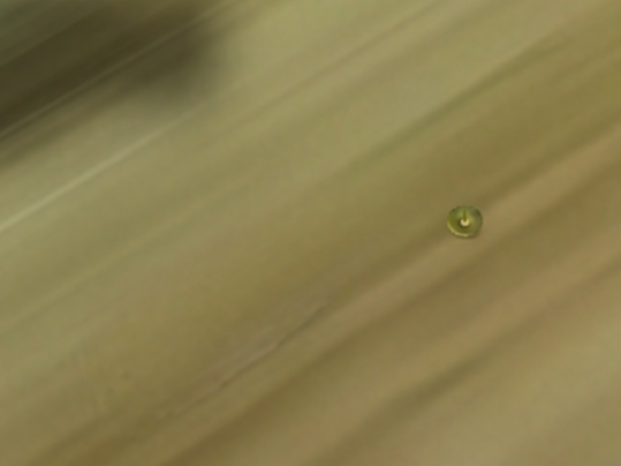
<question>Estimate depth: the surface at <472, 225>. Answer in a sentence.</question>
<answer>The surface at <472, 225> sits about 172 millimetres away.</answer>
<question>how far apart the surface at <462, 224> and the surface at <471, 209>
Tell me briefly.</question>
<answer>About 5 millimetres apart.</answer>
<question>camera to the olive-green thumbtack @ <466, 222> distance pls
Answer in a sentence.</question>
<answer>Its depth is about 172 millimetres.</answer>
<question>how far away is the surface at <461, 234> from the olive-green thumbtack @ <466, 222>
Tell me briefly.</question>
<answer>About 5 millimetres.</answer>
